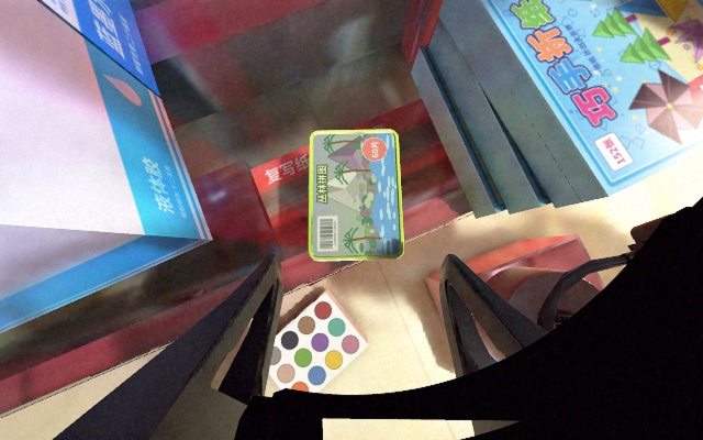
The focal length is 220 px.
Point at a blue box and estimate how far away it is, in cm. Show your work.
Pixel: (477, 131)
Endpoints: (431, 39), (517, 212)
Size in pixels = sqrt((517 - 431)^2 + (212 - 39)^2) = 193 px
True size ≈ 13.2 cm
Distance from the camera = focal length * true size / size in pixels = 220 * 13.2 / 193 = 15.0 cm
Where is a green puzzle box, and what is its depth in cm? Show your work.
Pixel: (354, 165)
Endpoints: (355, 129), (355, 260)
Size in pixels = 260 - 129 = 131 px
True size ≈ 9.4 cm
Distance from the camera = focal length * true size / size in pixels = 220 * 9.4 / 131 = 15.8 cm
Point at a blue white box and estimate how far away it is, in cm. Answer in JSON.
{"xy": [105, 19], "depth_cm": 16.1}
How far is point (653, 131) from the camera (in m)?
0.100
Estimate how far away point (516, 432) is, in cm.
1.2
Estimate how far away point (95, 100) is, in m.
0.124
